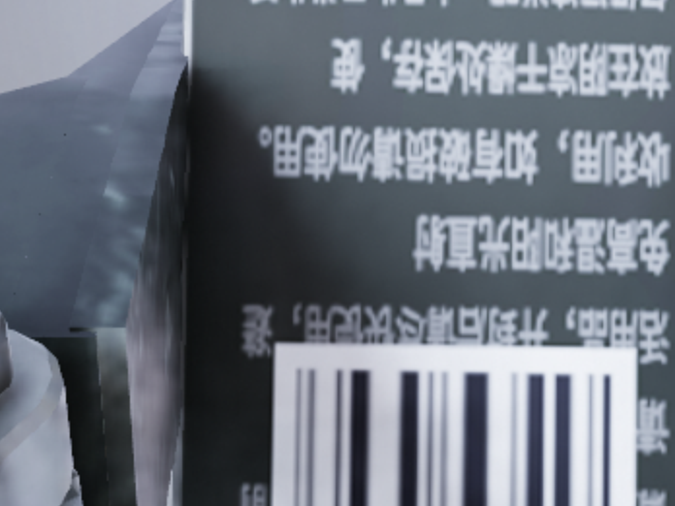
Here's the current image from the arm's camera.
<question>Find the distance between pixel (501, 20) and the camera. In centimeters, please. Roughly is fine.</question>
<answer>That's 11 centimetres.</answer>
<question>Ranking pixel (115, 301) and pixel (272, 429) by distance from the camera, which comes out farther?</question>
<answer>Pixel (272, 429), it's more distant.</answer>
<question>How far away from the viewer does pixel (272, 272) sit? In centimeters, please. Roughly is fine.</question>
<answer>11 centimetres, roughly.</answer>
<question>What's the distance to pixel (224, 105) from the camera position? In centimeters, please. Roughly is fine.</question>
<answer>The camera is 11 centimetres from pixel (224, 105).</answer>
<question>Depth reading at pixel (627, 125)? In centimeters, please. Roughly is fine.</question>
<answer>Close to 11 centimetres.</answer>
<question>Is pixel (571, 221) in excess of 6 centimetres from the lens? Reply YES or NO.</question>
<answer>YES</answer>
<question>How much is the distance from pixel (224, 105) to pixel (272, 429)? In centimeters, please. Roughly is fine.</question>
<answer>Looks like 2 centimetres.</answer>
